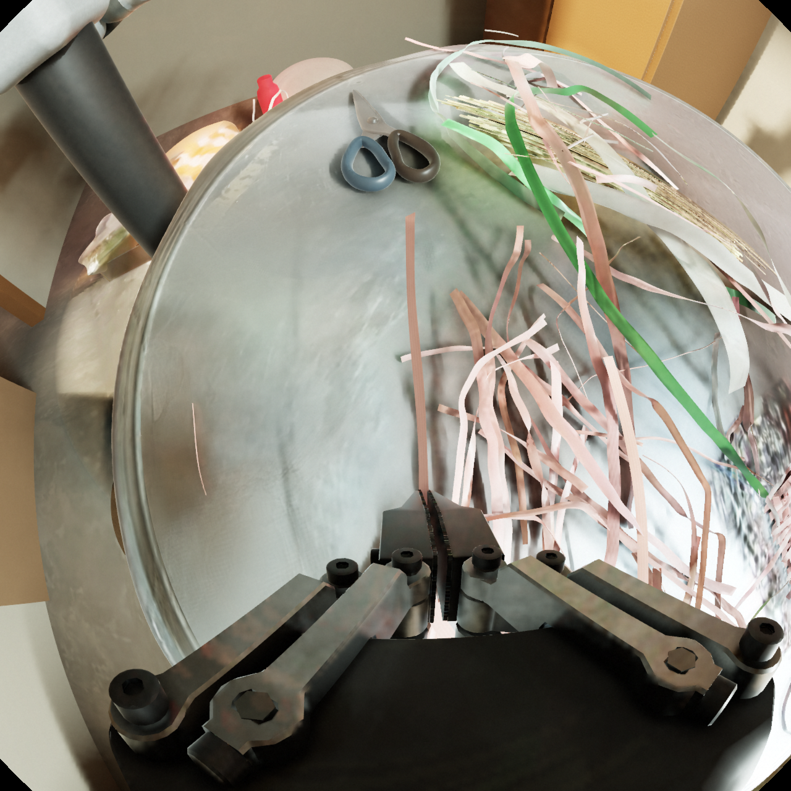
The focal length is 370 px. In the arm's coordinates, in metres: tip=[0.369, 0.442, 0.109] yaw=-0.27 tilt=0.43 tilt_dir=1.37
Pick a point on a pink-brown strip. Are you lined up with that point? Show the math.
Pink-brown strip: at (583, 304)
Where the gripper would land: (418, 498)
Offset right in the picture: about 0.097 m
Offset up in the picture: about 0.100 m
Picture right, in the arm's axes = (cos(yaw), sin(yaw)) = (cos(-0.27), sin(-0.27)) = (0.964, -0.267)
Picture up, in the arm's axes = (-sin(yaw), cos(yaw)) = (0.267, 0.964)
Move = offset right * picture right + offset up * picture up = 0.097 * (0.964, -0.267) + 0.100 * (0.267, 0.964) = (0.120, 0.071) m
Target = tip + move = (0.369, 0.442) + (0.120, 0.071) = (0.489, 0.513) m
Length of the move = sqrt(0.120^2 + 0.071^2) = 0.139 m
Lined up (within 0.02 m)? 0.139 >= 0.02, so no
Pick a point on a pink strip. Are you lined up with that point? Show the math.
Pink strip: at (584, 197)
Where the gripper would land: (418, 498)
Offset right in the picture: about 0.111 m
Offset up in the picture: about 0.173 m
Picture right, in the arm's axes = (cos(yaw), sin(yaw)) = (cos(-0.27), sin(-0.27)) = (0.964, -0.267)
Picture up, in the arm's axes = (-sin(yaw), cos(yaw)) = (0.267, 0.964)
Move = offset right * picture right + offset up * picture up = 0.111 * (0.964, -0.267) + 0.173 * (0.267, 0.964) = (0.153, 0.137) m
Target = tip + move = (0.369, 0.442) + (0.153, 0.137) = (0.522, 0.579) m
Length of the move = sqrt(0.153^2 + 0.137^2) = 0.205 m
Lined up (within 0.02 m)? 0.205 >= 0.02, so no
